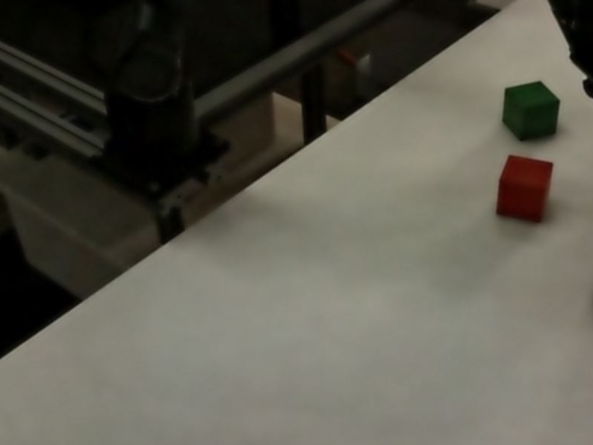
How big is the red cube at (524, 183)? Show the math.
Actual size ~ 6.8 cm
Edges: (518, 218), (529, 158)
Apparent size = sqrt((529 - 518)**2 + (218 - 158)**2) = 61 px
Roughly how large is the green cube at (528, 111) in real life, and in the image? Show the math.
Actual size ~ 7.4 cm
Edges: (502, 117), (559, 105)
Apparent size = sqrt((559 - 502)**2 + (117 - 105)**2) = 58 px
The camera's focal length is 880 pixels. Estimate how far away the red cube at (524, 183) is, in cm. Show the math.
Depth = focal length * actual size / apparent size = 880 * 6.8 / 61 = 98.1 cm
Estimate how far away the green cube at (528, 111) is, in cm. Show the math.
Depth = focal length * actual size / apparent size = 880 * 7.4 / 58 = 112.3 cm
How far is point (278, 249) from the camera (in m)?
0.945
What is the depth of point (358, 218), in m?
0.980
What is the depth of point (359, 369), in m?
0.813
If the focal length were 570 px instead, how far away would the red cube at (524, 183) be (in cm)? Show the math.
Depth = focal length * actual size / apparent size = 570 * 6.8 / 61 = 63.5 cm
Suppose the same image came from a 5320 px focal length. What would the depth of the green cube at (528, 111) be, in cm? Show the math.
Depth = focal length * actual size / apparent size = 5320 * 7.4 / 58 = 678.8 cm
